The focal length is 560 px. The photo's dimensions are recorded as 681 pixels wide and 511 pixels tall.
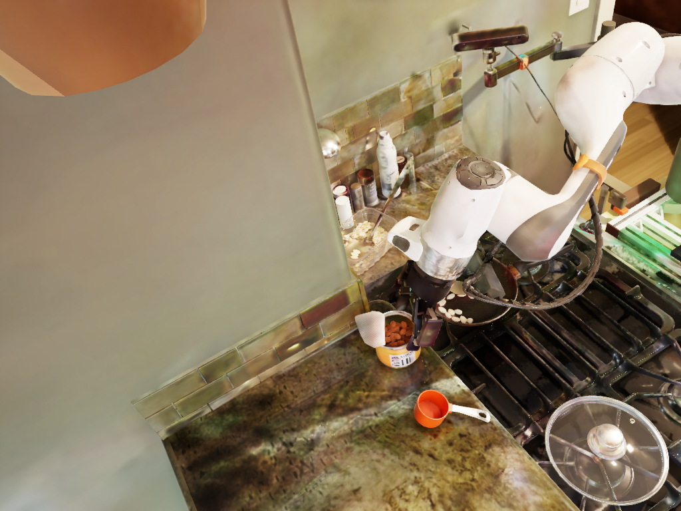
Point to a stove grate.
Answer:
(578,386)

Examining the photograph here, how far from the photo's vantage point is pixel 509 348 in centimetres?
119.2

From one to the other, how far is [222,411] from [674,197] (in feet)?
4.166

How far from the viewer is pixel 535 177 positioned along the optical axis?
202.5cm

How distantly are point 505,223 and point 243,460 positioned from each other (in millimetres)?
574

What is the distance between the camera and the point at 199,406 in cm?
99.1

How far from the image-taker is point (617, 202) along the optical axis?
4.859 ft

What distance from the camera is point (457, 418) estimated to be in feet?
3.040

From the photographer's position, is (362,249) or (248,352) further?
(362,249)

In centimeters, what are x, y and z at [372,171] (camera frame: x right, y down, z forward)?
(8.8, -22.7, 152.7)

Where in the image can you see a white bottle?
[390,156]

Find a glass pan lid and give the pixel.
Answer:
(579, 430)

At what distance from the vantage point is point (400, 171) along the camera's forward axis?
1565 mm

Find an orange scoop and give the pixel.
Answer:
(425, 409)

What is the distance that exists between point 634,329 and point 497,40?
2.366 ft

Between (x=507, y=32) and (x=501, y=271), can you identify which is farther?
(x=507, y=32)

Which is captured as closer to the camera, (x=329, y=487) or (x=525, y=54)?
(x=329, y=487)

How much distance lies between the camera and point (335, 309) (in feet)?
3.376

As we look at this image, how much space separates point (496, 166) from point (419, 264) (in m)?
0.186

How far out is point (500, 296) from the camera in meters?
0.882

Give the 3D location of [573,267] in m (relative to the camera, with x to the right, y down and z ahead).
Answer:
(0.520, 0.027, 1.253)
